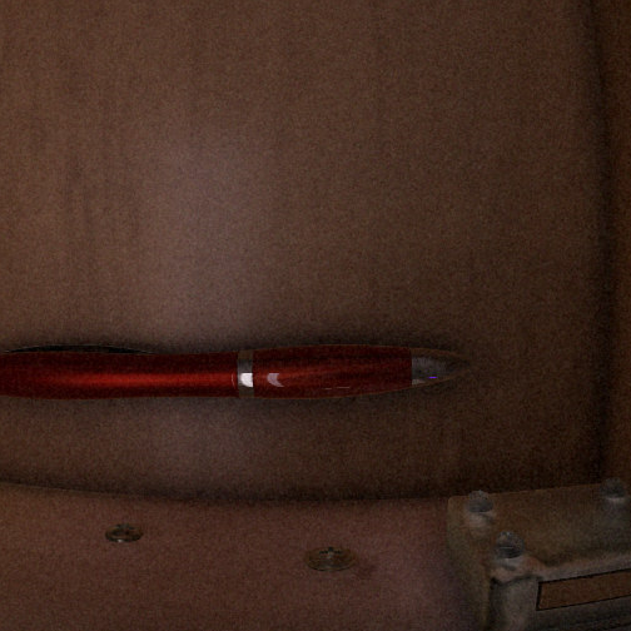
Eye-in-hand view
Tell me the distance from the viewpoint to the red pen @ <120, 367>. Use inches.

5.8 in.

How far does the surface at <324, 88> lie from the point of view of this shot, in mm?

153 mm.

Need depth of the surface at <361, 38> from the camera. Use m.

0.151 m.

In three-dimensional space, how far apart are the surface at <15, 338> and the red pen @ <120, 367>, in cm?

3.9 cm.

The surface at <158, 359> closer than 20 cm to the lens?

Yes.

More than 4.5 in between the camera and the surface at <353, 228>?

Yes.

